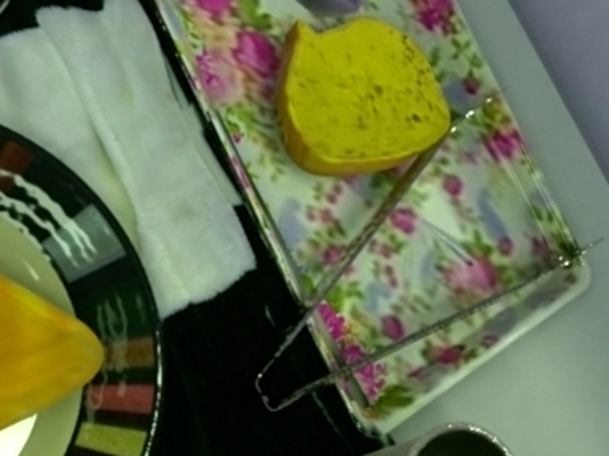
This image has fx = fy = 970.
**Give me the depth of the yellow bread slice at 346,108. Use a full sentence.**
The yellow bread slice at 346,108 is at a depth of 54 cm.

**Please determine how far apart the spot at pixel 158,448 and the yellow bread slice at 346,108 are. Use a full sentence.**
The segment joining the spot at pixel 158,448 and the yellow bread slice at 346,108 has a length of 21 cm.

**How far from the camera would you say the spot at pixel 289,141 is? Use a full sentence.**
Measured from the camera, the spot at pixel 289,141 is 54 cm away.

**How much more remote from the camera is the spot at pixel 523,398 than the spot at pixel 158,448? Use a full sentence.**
The additional distance from the camera to the spot at pixel 523,398, beyond the spot at pixel 158,448, is 14 cm.

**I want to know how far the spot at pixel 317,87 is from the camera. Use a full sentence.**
The spot at pixel 317,87 lies at roughly 54 cm from the camera.

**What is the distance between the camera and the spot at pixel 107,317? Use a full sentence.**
The range from the camera to the spot at pixel 107,317 is 45 cm.

